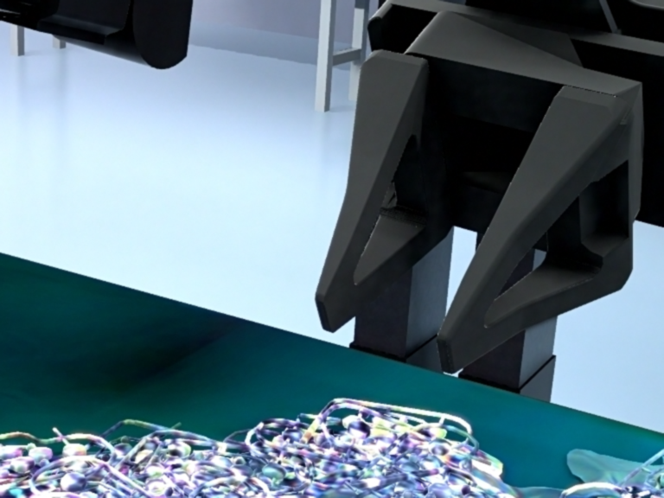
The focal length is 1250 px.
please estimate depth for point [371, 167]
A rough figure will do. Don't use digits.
fourteen inches
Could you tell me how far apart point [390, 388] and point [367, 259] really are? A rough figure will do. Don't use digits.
five inches
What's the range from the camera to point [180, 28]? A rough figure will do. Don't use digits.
thirty-six inches
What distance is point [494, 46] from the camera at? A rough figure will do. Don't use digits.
fourteen inches
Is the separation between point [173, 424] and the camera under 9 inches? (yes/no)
no
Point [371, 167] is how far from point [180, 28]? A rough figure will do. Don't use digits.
twenty-four inches
